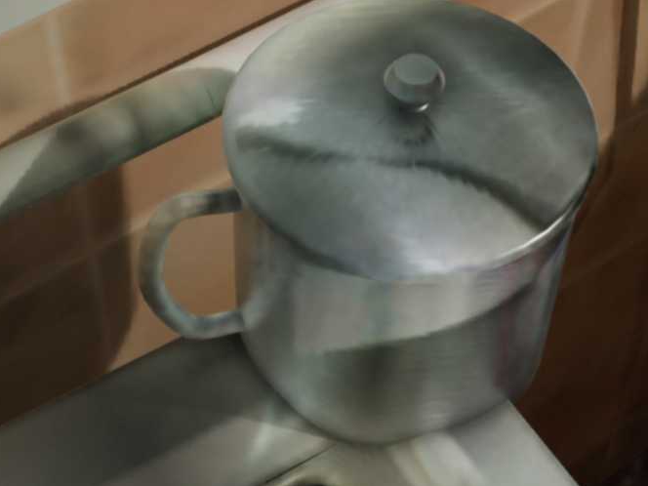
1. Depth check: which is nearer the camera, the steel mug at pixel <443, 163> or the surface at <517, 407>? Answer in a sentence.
The steel mug at pixel <443, 163> is closer to the camera.
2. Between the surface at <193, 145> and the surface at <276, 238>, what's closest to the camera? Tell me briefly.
The surface at <276, 238>.
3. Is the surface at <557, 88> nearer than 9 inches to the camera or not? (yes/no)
no
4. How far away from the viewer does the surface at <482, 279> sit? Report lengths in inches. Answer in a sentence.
I'd estimate 19.8 inches.
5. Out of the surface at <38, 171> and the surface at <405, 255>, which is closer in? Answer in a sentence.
That's the surface at <405, 255>.
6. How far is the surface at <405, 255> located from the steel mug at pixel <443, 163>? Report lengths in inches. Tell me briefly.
~1.4 inches
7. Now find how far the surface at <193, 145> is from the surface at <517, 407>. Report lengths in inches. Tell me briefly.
About 21.3 inches.
